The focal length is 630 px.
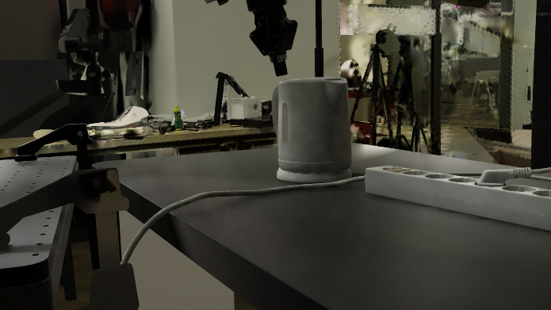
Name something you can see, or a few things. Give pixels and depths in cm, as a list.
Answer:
- white electric kettle (314,139): 106.9 cm
- white power strip (505,198): 75.9 cm
- extension cord cable (279,189): 99.4 cm

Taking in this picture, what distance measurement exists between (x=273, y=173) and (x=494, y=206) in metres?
0.506

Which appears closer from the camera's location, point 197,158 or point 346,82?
point 346,82

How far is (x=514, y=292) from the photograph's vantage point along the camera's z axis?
20.66 inches

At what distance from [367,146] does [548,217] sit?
901 millimetres

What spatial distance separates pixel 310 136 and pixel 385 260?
0.469 m

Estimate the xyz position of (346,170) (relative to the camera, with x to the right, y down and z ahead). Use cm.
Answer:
(12.5, 2.8, 110.9)

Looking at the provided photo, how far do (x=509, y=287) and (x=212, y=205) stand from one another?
47.2 centimetres

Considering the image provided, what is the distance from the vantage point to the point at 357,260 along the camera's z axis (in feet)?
2.052

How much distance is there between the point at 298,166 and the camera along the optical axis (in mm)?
1082

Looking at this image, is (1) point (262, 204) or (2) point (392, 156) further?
(2) point (392, 156)

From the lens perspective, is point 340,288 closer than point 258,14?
Yes

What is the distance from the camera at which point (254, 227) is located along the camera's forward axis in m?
0.769

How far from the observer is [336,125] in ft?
3.538

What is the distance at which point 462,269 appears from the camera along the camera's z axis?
58.8 cm

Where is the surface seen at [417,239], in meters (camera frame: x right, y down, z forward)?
(0.159, 0.094, 0.701)

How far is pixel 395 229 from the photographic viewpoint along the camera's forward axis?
0.746 metres

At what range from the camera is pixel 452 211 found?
32.93 inches
